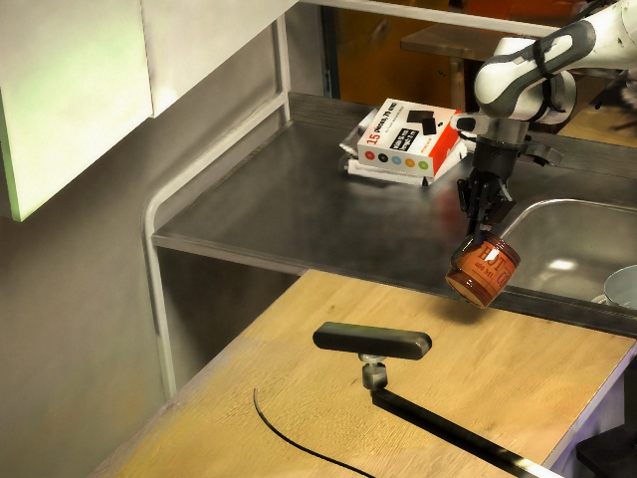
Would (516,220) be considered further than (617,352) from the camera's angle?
Yes

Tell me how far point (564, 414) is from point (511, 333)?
0.27 meters

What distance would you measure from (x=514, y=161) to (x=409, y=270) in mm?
388

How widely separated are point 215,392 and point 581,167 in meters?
1.01

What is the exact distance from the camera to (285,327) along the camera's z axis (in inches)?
140.12

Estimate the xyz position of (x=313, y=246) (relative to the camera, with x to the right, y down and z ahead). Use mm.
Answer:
(-10, 14, 3817)

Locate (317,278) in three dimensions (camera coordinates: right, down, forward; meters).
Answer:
(-0.003, 0.072, 3.699)

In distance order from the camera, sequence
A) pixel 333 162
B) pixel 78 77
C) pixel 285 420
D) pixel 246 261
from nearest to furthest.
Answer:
pixel 78 77 → pixel 285 420 → pixel 246 261 → pixel 333 162

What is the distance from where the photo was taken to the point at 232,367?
3456 mm

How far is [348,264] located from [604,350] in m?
0.56

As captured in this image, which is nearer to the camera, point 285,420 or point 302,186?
point 285,420

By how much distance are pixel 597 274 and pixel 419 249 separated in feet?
1.26

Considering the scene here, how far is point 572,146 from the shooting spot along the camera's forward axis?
398.5 centimetres

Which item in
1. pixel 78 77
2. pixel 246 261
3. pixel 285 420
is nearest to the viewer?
pixel 78 77

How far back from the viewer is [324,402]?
333.9cm

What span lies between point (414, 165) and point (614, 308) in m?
0.62

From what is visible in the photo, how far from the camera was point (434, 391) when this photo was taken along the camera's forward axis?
334.1 cm

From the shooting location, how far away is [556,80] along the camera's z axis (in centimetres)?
328.7

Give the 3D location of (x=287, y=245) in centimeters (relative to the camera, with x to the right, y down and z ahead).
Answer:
(-6.0, 1.2, 382.9)

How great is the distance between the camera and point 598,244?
12.817 feet

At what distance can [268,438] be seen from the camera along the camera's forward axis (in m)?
3.26

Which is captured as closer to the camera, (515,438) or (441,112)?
(515,438)

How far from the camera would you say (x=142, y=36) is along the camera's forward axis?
3209mm
